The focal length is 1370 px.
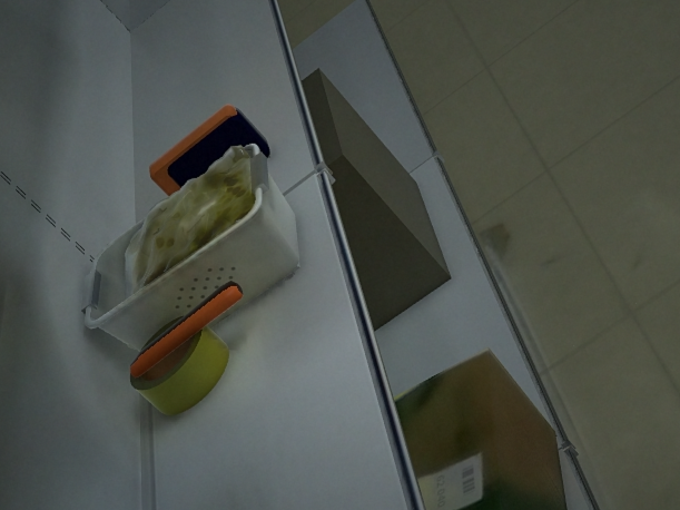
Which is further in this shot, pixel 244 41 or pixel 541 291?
pixel 541 291

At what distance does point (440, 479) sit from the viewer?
1.715 m

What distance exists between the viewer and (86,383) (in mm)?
1427

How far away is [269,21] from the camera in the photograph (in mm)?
2052

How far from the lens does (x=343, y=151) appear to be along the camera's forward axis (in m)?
2.208

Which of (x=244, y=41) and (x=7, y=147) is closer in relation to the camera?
(x=7, y=147)

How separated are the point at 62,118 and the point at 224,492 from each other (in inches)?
29.83

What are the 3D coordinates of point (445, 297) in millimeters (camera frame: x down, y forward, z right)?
(72, 2317, 179)

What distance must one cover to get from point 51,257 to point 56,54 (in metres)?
0.563

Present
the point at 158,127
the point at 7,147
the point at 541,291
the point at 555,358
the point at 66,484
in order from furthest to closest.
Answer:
the point at 541,291, the point at 555,358, the point at 158,127, the point at 7,147, the point at 66,484

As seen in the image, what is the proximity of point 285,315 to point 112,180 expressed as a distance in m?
0.538

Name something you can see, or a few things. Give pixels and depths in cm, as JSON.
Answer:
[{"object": "orange bar", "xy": [157, 353], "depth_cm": 143.9}]

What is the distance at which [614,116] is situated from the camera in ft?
8.514

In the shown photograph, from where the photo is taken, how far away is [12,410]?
4.145 feet

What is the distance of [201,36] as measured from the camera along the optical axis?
219.9 centimetres

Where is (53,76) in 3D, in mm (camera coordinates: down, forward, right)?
(-255, 1945, -408)

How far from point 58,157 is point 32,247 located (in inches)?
10.53

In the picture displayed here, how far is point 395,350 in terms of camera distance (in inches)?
90.75
